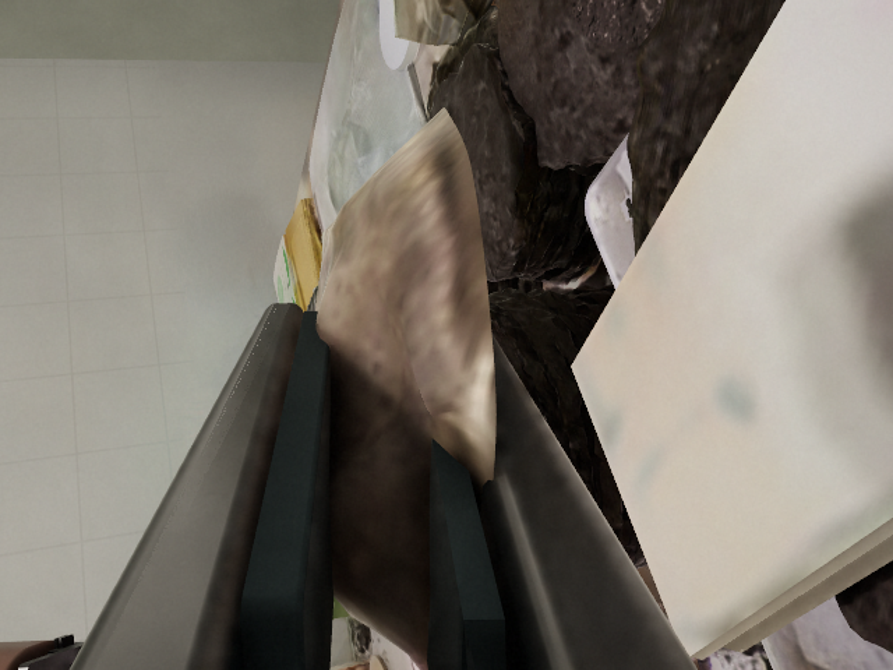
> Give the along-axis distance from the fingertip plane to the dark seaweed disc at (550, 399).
29.6 centimetres.
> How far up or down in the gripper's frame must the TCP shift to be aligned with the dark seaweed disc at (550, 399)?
Down by 14.9 centimetres.
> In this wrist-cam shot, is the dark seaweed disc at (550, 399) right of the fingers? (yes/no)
Yes.
